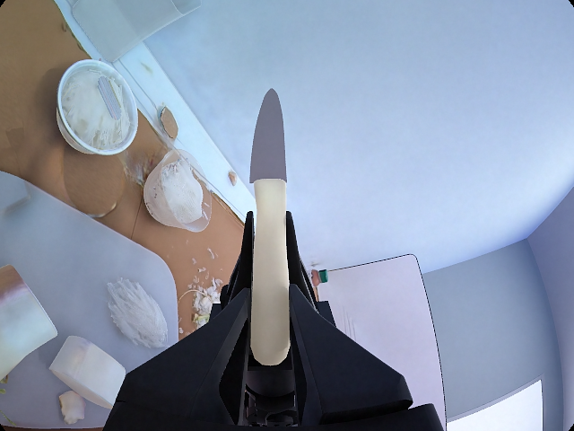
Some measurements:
(1) Range to the knife at pixel (267, 131)?
Solution: Approx. 16.5 centimetres
(2) Guess how far the spot at (104, 250) is from the lens.
Solution: Approx. 20.7 centimetres
(3) The spot at (182, 159) or the spot at (71, 342): which one is farther away from the camera?
Solution: The spot at (182, 159)
